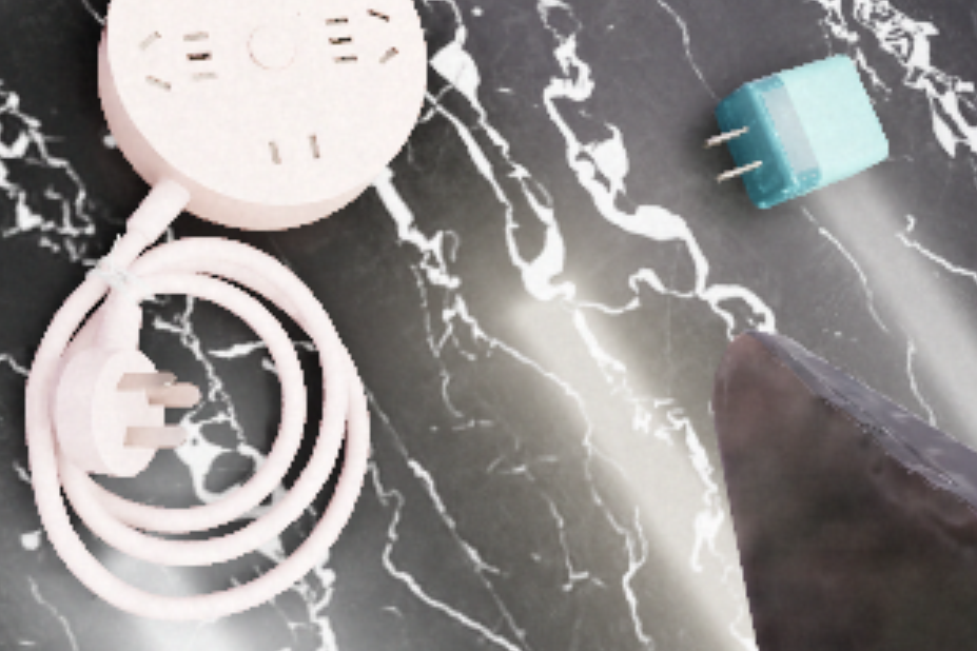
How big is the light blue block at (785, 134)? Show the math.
Actual span: about 5.0 cm
Edges: (734, 155), (869, 101)
Apparent span = sqrt((869 - 734)^2 + (155 - 101)^2) = 145 px
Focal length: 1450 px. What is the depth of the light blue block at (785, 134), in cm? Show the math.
Distance from the camera = focal length * actual span / apparent span = 1450 * 5.0 / 145 = 50.0 cm
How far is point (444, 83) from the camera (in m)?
0.49
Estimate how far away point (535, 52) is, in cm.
50.5
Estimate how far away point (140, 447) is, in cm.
41.2
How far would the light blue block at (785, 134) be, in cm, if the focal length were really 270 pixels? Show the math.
Distance from the camera = focal length * actual span / apparent span = 270 * 5.0 / 145 = 9.3 cm
